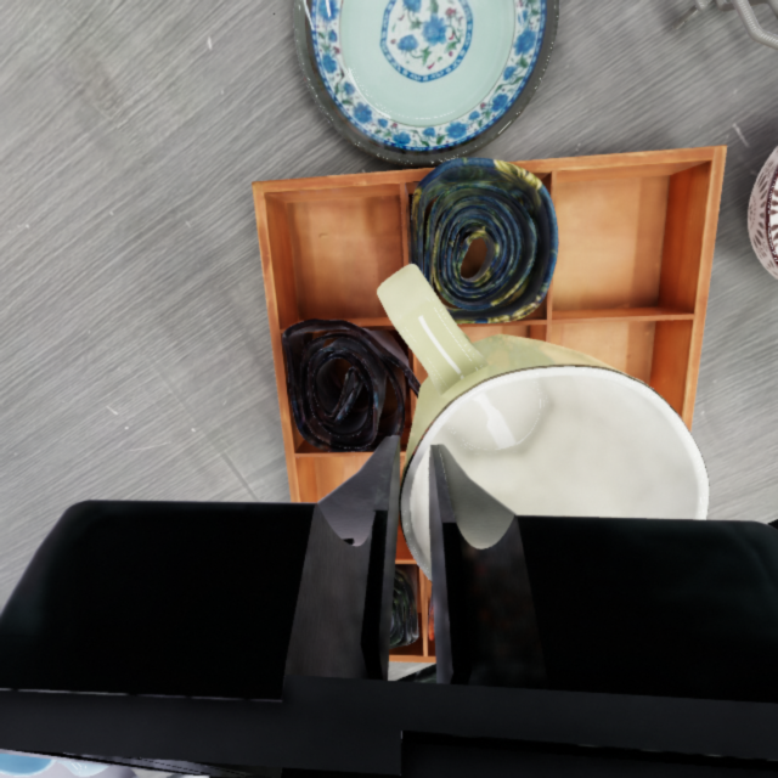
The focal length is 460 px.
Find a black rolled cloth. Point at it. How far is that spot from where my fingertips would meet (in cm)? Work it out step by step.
Where the fingertips would meet: pixel (414, 436), depth ≈ 14.5 cm
Black rolled cloth: pixel (309, 376), depth ≈ 29.2 cm
Forward = object depth − fingertip depth = 29.2 − 14.5 = 14.7 cm
Right of the fingertips ≈ -5.9 cm
Down from the fingertips ≈ -2.3 cm
Total distance = √(forward² + right² + down²) = √(14.7² + (-5.9)² + (-2.3)²) = 16.0 cm
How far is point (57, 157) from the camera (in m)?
0.321
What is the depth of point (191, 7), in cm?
29.0
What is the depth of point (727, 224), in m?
0.298
